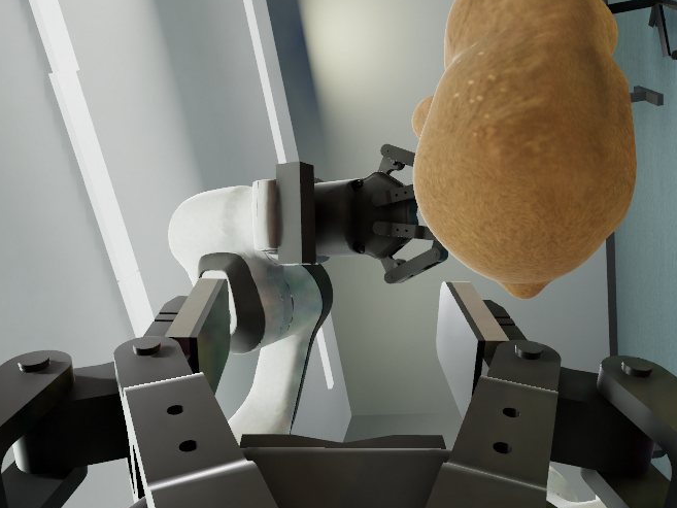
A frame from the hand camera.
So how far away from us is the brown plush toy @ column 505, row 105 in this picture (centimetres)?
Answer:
33.0 cm
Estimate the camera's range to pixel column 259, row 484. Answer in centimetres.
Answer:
6.6 cm
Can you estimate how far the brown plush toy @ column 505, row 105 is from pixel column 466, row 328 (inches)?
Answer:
9.2 in
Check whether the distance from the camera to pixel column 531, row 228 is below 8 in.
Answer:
no
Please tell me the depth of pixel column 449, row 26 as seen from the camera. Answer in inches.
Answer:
15.8 in
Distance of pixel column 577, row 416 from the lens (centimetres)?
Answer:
10.8 cm
